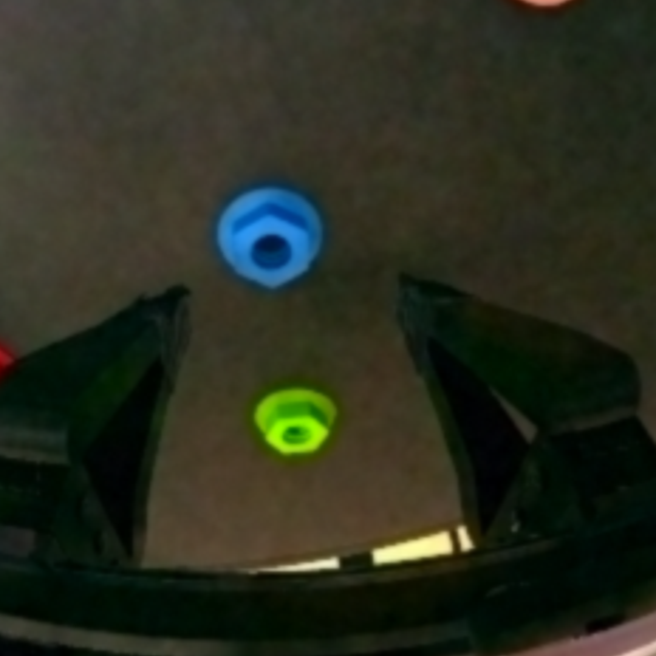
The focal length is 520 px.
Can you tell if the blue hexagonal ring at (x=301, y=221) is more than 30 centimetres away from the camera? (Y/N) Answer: N
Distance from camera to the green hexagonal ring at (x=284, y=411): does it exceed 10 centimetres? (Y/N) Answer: Y
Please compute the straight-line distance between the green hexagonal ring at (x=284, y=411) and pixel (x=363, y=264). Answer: 7 centimetres
